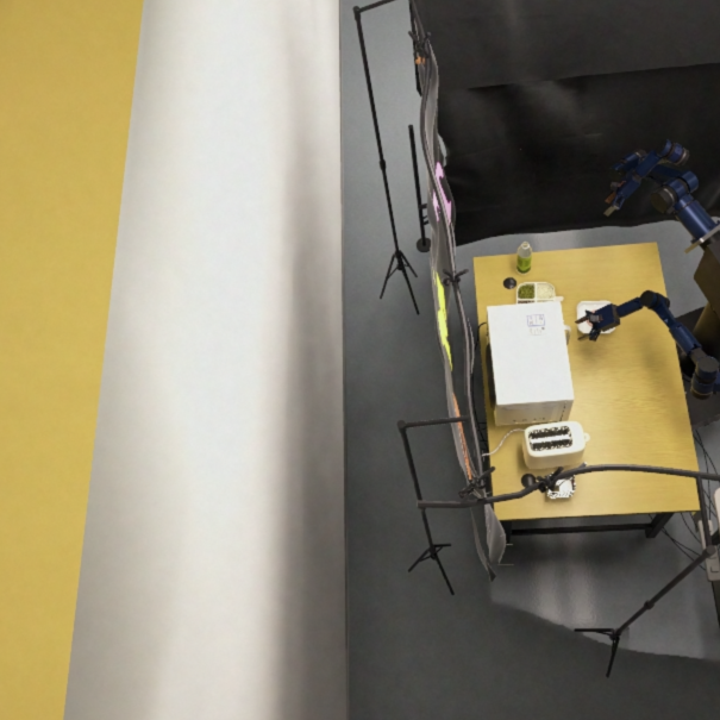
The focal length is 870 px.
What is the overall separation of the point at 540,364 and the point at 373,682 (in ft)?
5.369

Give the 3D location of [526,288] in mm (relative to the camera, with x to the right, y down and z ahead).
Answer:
(722, -309, 3783)

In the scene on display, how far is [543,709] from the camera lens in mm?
3743

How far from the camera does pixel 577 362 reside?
11.891 feet

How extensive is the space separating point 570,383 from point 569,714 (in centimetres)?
148.2

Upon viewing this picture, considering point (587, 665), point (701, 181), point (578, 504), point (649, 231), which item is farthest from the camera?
point (649, 231)

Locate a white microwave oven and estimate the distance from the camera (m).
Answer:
[514, 350], 3.405 m

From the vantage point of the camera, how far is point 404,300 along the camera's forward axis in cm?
463.9

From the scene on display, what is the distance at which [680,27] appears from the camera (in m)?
3.254

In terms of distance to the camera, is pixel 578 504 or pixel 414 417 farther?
pixel 414 417

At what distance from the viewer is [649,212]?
460.0cm

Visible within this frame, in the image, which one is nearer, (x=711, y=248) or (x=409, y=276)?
(x=711, y=248)

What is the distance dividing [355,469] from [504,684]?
119.9cm

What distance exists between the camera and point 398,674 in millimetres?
3877

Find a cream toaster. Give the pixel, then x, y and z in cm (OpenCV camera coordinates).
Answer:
[551, 452], at (72.8, 35.2, 331.3)

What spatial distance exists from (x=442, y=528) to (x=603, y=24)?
2279 millimetres

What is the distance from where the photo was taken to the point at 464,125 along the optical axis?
3736 mm

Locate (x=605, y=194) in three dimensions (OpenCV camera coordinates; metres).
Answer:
(1.230, -0.830, 4.387)

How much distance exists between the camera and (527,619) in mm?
3902
